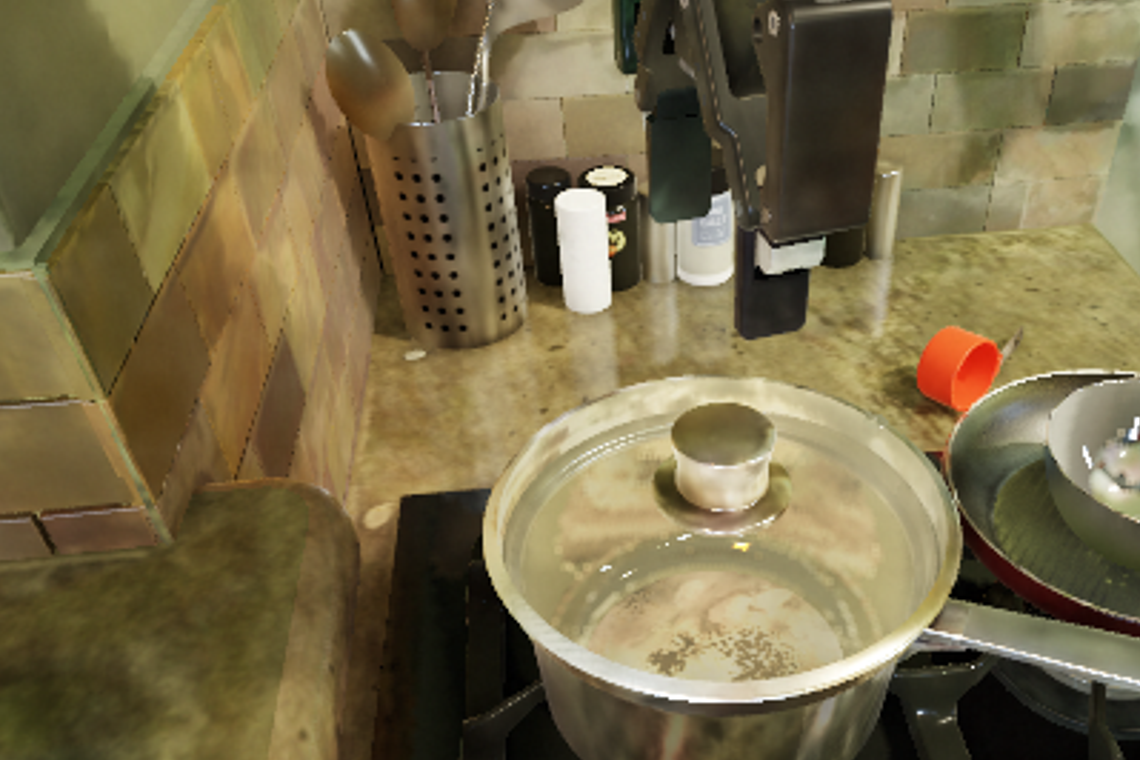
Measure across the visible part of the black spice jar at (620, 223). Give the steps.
Actual size ≈ 9.6 cm
Opposite edges: (601, 165), (639, 281)
Size in the image = sqrt((639 - 601)^2 + (281 - 165)^2) = 122 px
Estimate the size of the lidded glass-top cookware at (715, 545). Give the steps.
Actual size ≈ 18.7 cm
Opposite edges: (482, 545), (962, 545)
Size in the image = 962 - 482 = 480 px
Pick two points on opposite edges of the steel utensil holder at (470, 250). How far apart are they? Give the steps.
Actual size ≈ 9.3 cm
Opposite edges: (383, 218), (513, 201)
Size in the image = sqrt((513 - 383)^2 + (218 - 201)^2) = 131 px
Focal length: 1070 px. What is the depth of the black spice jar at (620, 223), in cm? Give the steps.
Depth = focal length * actual size / size in the image = 1070 * 9.6 / 122 = 84.2 cm
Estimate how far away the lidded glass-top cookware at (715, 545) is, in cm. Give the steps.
Depth = focal length * actual size / size in the image = 1070 * 18.7 / 480 = 41.7 cm
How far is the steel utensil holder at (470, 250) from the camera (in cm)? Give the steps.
Depth = focal length * actual size / size in the image = 1070 * 9.3 / 131 = 76.0 cm
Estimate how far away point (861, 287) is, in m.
0.88
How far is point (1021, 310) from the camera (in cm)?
85.5
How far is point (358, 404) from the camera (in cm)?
76.2
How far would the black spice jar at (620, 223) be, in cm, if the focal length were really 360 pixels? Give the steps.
Depth = focal length * actual size / size in the image = 360 * 9.6 / 122 = 28.3 cm
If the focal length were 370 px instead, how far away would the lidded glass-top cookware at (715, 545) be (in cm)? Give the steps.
Depth = focal length * actual size / size in the image = 370 * 18.7 / 480 = 14.4 cm
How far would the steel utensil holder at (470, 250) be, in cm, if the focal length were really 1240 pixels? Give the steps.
Depth = focal length * actual size / size in the image = 1240 * 9.3 / 131 = 88.0 cm
